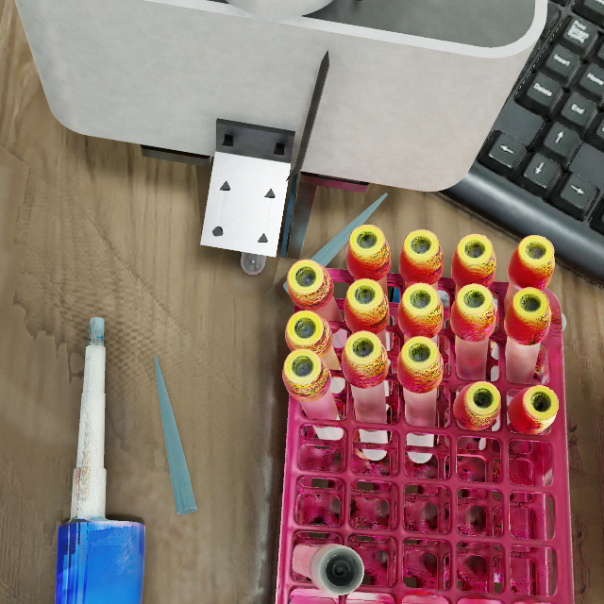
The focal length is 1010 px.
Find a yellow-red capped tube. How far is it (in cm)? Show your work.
Position in the image: (424, 252)
Endpoints: (399, 260), (443, 260)
Size in pixels = 443 - 399 = 44 px
True size ≈ 1.6 cm
Depth = focal length × true size / size in pixels = 1010 × 1.6 / 44 = 36.7 cm
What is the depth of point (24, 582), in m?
0.418
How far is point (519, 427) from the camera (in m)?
0.378
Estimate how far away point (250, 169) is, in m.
0.357
